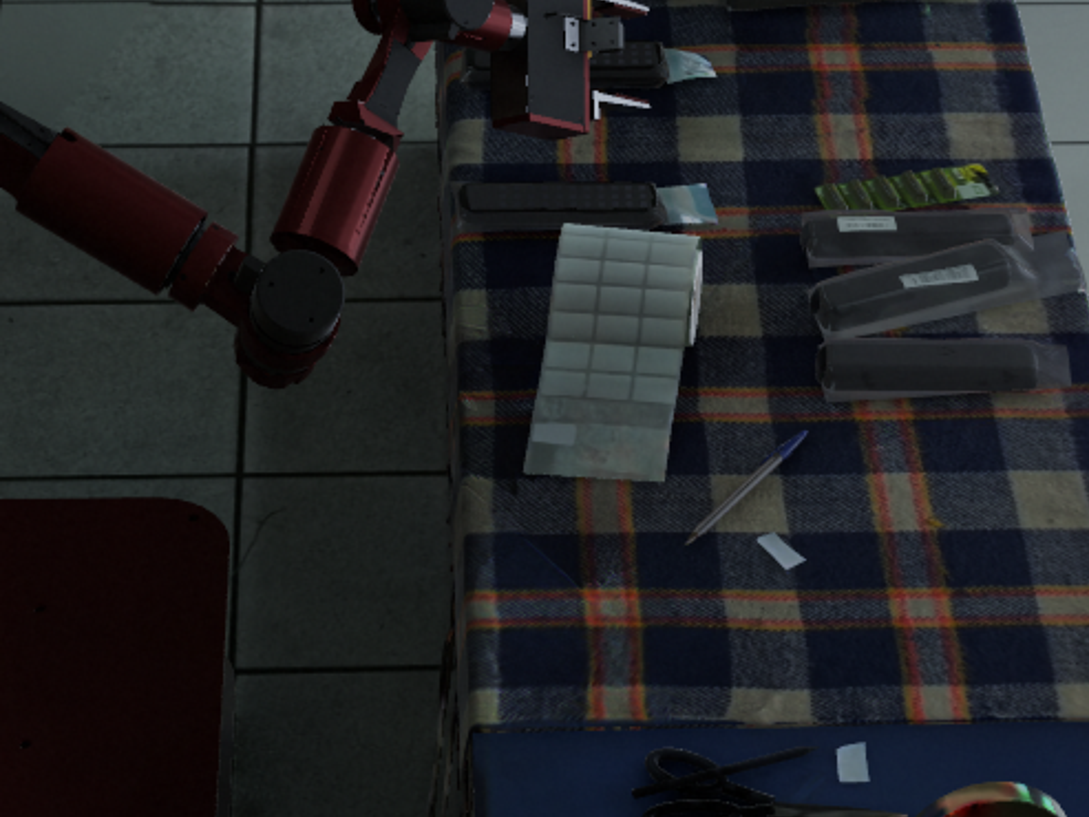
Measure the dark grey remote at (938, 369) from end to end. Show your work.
Actual span ~ 20.0 cm
Endpoints: (815, 369), (1068, 369)
Span in pixels = 1068 - 815 = 253 px
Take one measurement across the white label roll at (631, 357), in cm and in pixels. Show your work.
Actual span ~ 10.9 cm
Endpoints: (546, 344), (682, 365)
Span in pixels = sqrt((682 - 546)**2 + (365 - 344)**2) = 138 px
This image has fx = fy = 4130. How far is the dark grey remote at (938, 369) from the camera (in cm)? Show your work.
Distance from the camera = focal length * actual span / span in pixels = 4130 * 20.0 / 253 = 326.5 cm
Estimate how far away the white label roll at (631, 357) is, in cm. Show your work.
Distance from the camera = focal length * actual span / span in pixels = 4130 * 10.9 / 138 = 326.2 cm
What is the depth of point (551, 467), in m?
3.17
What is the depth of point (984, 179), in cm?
350.5
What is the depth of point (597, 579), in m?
3.06
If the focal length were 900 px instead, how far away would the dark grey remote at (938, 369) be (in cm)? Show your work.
Distance from the camera = focal length * actual span / span in pixels = 900 * 20.0 / 253 = 71.1 cm
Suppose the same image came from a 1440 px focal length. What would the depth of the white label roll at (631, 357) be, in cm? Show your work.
Distance from the camera = focal length * actual span / span in pixels = 1440 * 10.9 / 138 = 113.7 cm
